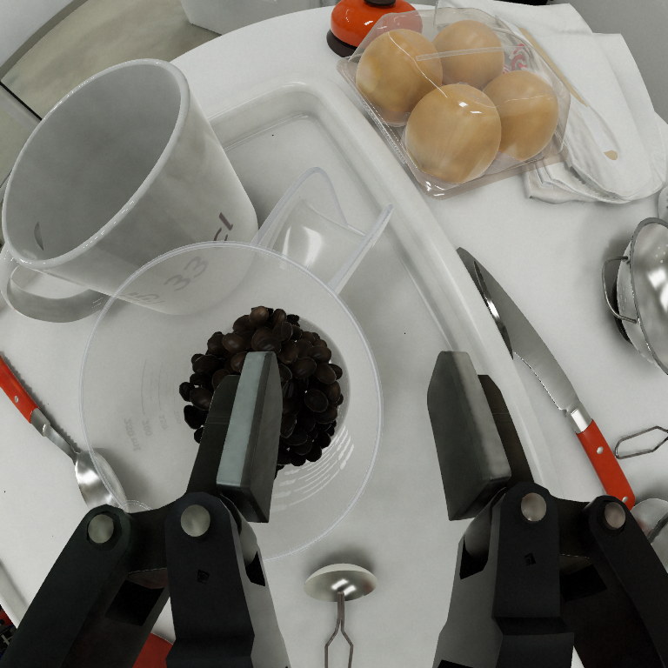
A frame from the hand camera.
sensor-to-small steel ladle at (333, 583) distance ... 14.7cm
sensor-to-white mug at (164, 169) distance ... 7.2cm
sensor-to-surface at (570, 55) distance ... 15.6cm
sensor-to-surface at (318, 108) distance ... 16.2cm
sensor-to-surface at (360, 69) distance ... 13.5cm
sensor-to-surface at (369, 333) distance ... 16.1cm
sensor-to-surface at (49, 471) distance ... 15.5cm
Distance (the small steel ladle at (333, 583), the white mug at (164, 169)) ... 19.7cm
